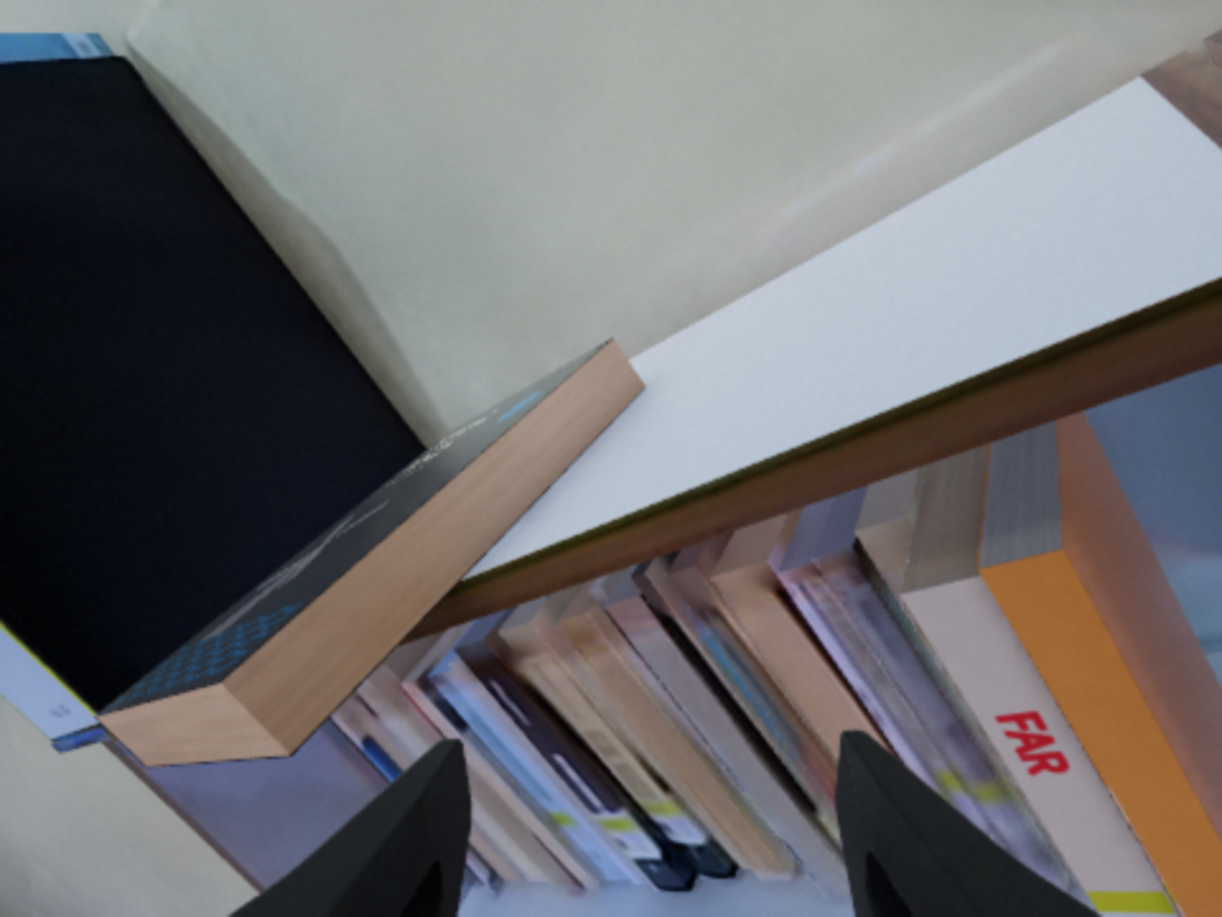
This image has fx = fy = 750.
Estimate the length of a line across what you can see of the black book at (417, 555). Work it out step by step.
Actual span ≈ 23.0 cm
Opposite edges: (154, 766), (641, 377)
Span in the image = √((641 − 154)² + (766 − 377)²) = 623 px
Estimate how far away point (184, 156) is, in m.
0.493
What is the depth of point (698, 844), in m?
0.456
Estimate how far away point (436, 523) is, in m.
0.247
